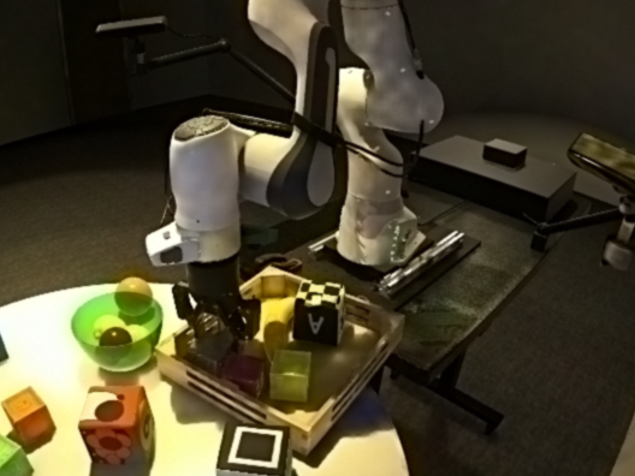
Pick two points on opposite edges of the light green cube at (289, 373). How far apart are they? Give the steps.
Actual size: about 7.3 cm
Edges: (287, 400), (292, 351)
Size in pixels = sqrt((292 - 287)^2 + (400 - 351)^2) = 49 px
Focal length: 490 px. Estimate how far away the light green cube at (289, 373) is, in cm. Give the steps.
Depth = focal length * actual size / size in pixels = 490 * 7.3 / 49 = 73.0 cm
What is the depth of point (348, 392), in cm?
66.8
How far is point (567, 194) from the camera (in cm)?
135.6
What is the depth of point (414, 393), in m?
2.092
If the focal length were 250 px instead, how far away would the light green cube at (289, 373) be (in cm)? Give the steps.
Depth = focal length * actual size / size in pixels = 250 * 7.3 / 49 = 37.2 cm
